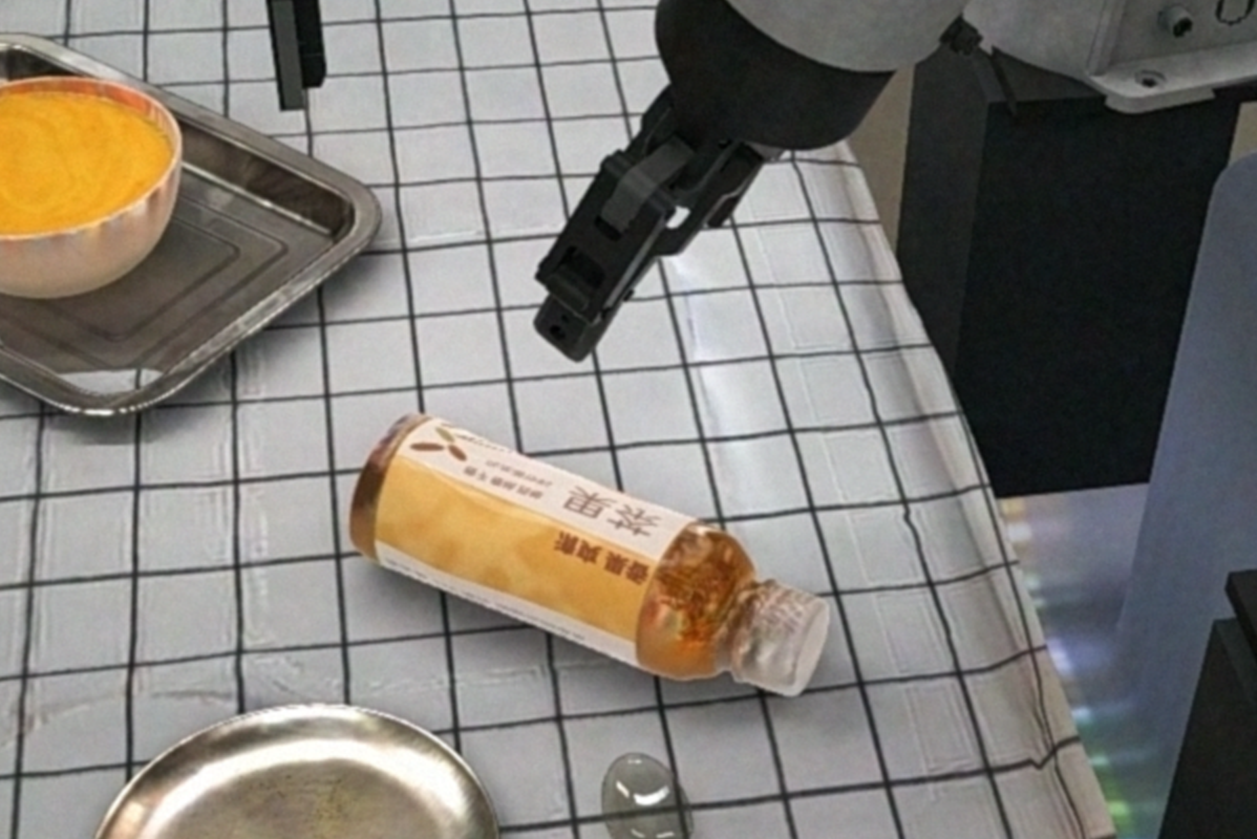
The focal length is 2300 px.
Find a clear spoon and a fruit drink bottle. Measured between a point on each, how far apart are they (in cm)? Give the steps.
Clear spoon: pixel (635, 809), depth: about 82.7 cm
Fruit drink bottle: pixel (702, 587), depth: about 83.6 cm
Offset in the image plane: about 8.2 cm
Depth offset = 83.6 - 82.7 = 0.9 cm
Straight-line distance = sqrt(offset in the image plane^2 + depth offset^2) = sqrt(8.2^2 + 0.9^2) = 8.2 cm
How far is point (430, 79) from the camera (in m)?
1.145
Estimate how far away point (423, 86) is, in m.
1.140
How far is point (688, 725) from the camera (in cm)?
85.8
